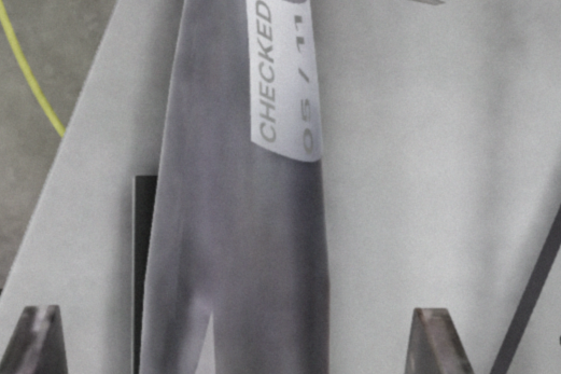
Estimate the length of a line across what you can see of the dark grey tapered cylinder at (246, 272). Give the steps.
True size ≈ 5.2 cm
Opposite edges: (132, 271), (329, 273)
Apparent size = √((329 - 132)² + (273 - 271)²) = 197 px
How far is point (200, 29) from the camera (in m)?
0.185
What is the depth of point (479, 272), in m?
0.223
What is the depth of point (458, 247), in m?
0.222
